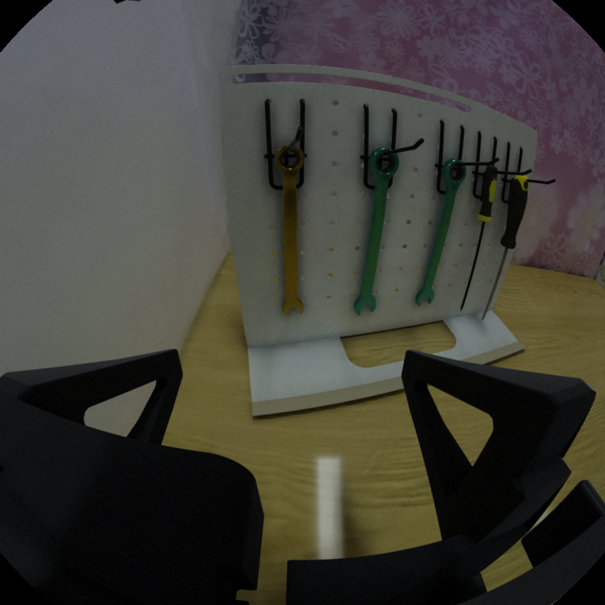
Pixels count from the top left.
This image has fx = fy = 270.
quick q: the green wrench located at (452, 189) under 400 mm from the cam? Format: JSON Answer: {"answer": true}
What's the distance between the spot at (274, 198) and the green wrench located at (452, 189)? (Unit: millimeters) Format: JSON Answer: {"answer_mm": 165}
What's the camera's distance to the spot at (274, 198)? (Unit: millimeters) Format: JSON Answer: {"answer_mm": 206}
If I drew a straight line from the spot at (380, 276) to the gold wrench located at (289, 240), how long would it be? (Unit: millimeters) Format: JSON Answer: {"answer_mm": 106}
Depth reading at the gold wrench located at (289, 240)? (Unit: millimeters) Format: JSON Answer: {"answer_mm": 220}
